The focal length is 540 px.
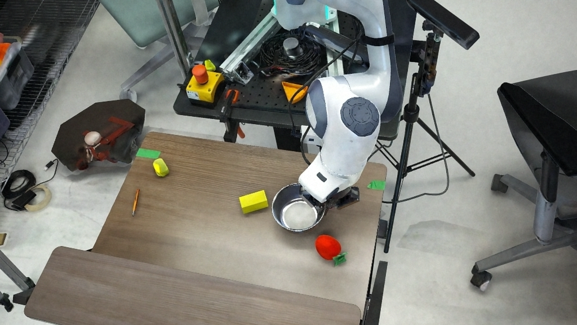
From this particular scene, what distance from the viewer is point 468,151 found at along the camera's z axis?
210.6 centimetres

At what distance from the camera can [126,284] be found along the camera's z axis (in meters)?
1.033

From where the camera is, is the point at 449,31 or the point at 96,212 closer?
the point at 449,31

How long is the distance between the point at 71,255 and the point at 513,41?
2.089 m

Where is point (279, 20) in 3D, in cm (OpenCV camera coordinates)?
(-2.4, -39.2, 148.5)

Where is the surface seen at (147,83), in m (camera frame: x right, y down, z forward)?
(-0.652, -0.366, 2.480)

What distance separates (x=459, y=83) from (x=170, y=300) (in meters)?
1.716

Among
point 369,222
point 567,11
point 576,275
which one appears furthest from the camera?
point 567,11

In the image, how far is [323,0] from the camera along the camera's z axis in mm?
901

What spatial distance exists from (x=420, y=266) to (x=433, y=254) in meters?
0.066

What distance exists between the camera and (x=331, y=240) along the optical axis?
44.77 inches

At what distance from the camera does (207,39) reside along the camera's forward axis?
1582 millimetres

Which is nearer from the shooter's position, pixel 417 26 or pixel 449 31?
pixel 449 31

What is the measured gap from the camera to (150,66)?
234.7cm

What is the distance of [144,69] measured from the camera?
7.706 ft

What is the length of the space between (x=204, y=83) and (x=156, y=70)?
1.207 meters

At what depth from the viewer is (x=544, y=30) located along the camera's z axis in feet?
7.944

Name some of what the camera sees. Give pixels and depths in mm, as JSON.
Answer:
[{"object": "chair", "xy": [541, 141], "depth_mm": 1200}, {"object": "tomato", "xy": [333, 249], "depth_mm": 1128}, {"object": "bar clamp", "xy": [232, 134], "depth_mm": 1435}, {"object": "charger", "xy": [26, 198], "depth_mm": 2135}, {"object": "bag", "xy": [114, 126], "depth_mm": 2114}]
